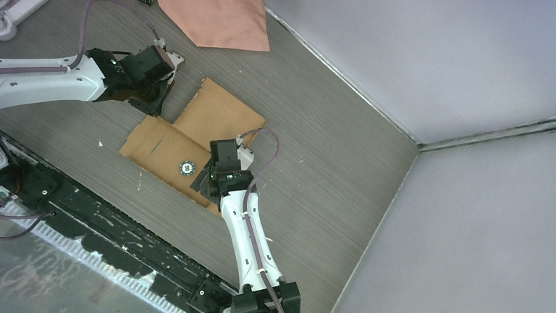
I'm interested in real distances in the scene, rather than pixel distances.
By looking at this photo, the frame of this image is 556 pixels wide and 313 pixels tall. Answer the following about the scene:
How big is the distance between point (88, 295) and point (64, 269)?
80 mm

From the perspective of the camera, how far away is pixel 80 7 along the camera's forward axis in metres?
0.778

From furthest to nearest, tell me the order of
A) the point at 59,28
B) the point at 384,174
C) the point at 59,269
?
the point at 384,174
the point at 59,28
the point at 59,269

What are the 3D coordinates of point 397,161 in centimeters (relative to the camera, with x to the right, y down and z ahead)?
(40.2, 1.8, 102.7)

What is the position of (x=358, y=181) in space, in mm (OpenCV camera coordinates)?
(256, 79, 971)

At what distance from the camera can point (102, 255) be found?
0.724 metres

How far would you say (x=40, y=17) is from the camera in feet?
2.450

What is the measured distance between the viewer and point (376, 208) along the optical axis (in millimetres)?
981

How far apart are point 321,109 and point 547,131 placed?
22.13 inches

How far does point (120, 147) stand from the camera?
0.769m

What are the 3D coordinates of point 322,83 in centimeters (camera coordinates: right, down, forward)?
(14.1, -23.1, 97.2)

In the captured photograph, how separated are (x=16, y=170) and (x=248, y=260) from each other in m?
0.521

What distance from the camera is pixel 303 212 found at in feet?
2.956

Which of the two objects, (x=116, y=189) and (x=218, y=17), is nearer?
(x=116, y=189)

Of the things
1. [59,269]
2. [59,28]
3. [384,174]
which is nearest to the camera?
[59,269]

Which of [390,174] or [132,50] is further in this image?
[390,174]

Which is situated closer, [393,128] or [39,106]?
[39,106]

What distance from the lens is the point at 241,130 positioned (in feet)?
2.727

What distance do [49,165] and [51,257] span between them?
22.1cm

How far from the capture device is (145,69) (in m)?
0.576

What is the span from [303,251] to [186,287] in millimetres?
331

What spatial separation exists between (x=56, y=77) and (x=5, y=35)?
0.440 metres

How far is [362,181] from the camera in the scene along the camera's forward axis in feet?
3.200
